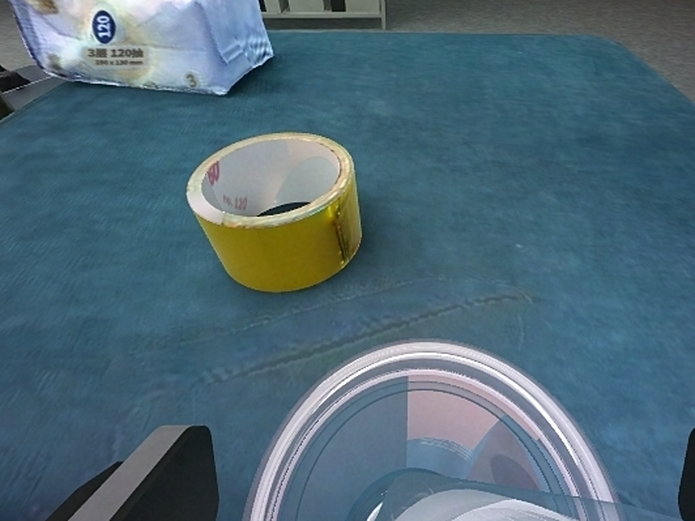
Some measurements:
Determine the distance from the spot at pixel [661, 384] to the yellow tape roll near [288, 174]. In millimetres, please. Straight-line distance, the spot at pixel [661, 384] to the yellow tape roll near [288, 174]: 248 mm.
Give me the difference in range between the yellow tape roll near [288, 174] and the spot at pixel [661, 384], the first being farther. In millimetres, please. The distance from the camera to the yellow tape roll near [288, 174] exceeds that to the spot at pixel [661, 384] by 104 mm.
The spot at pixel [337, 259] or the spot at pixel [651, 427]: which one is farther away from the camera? Out of the spot at pixel [337, 259] and the spot at pixel [651, 427], the one further from the camera is the spot at pixel [337, 259].
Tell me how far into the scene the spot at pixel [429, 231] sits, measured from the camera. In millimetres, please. Judging by eye, the spot at pixel [429, 231] is 240 mm from the camera.
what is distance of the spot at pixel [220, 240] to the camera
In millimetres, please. The distance from the camera to the spot at pixel [220, 240] is 199 mm.
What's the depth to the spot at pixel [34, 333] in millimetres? In camera coordinates, the spot at pixel [34, 333] has a depth of 225 mm.
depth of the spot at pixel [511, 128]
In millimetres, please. Judging by eye, the spot at pixel [511, 128] is 319 mm from the camera.
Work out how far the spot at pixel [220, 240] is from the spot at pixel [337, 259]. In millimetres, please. Going straight from the spot at pixel [220, 240] to the spot at pixel [337, 259] covers 63 mm.
